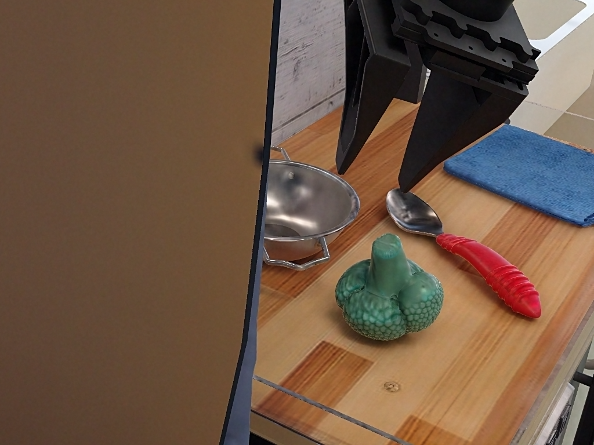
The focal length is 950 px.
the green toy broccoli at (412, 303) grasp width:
47 millimeters
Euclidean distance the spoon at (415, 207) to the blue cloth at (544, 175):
111 millimeters
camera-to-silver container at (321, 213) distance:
573 millimeters
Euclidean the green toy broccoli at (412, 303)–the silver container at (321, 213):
129 millimeters
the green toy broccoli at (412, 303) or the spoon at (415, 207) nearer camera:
the green toy broccoli
